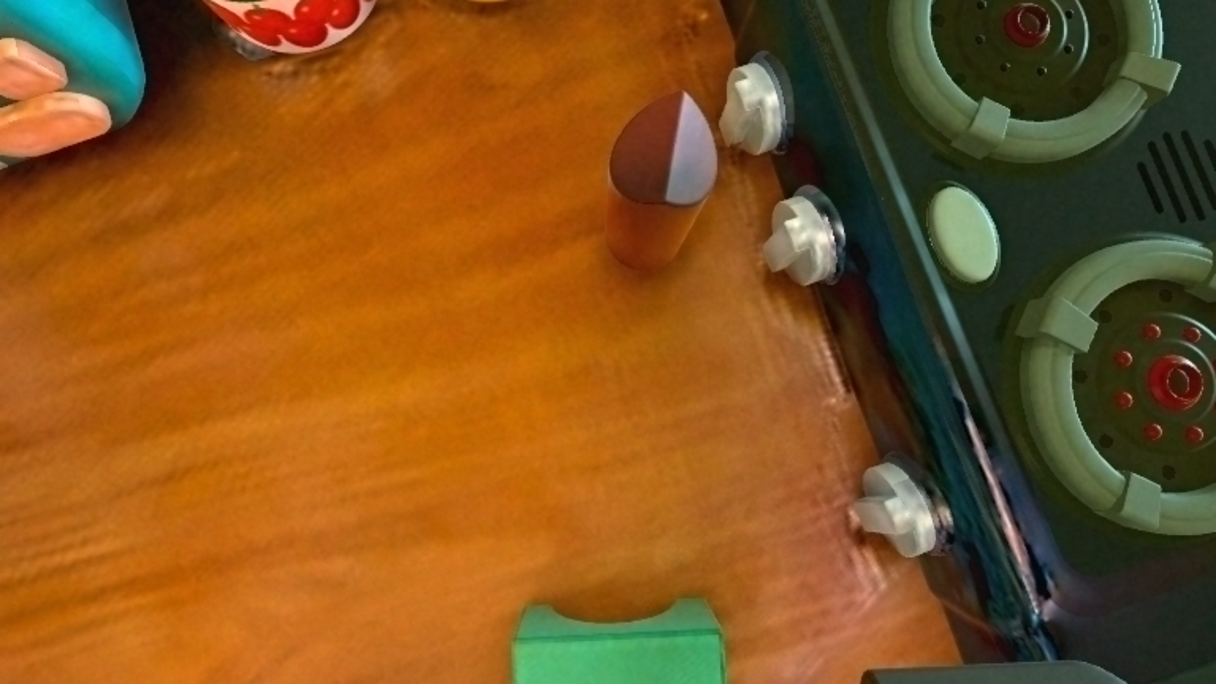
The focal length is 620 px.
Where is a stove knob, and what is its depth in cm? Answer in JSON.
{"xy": [760, 121], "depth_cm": 19.9}
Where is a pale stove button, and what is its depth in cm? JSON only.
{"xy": [977, 255], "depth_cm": 17.9}
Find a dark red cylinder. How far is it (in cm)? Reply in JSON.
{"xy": [667, 200], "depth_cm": 14.5}
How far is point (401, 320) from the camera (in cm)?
21.8
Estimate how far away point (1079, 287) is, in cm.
17.5
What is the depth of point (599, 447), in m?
0.215
